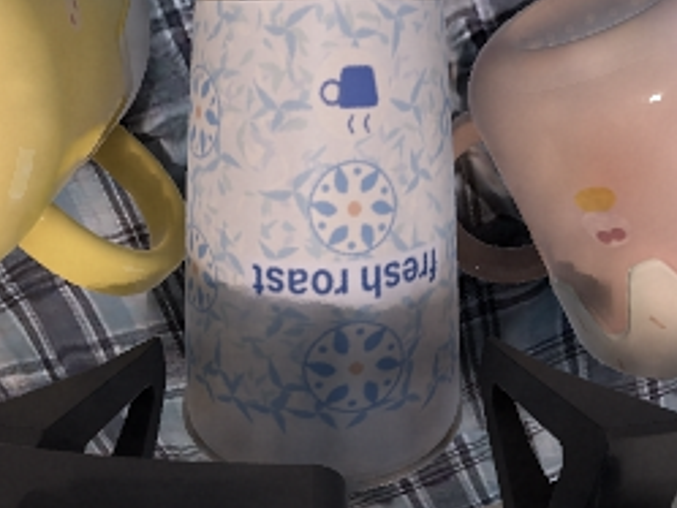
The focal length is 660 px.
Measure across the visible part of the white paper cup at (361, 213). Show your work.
Physical size ≈ 6.7 cm
Edge pixels: (188, 213), (456, 213)
Size in pixels = 456 − 188 = 268 px
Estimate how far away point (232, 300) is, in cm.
15.6
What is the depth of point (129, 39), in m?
0.17
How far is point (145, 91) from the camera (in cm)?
20.2
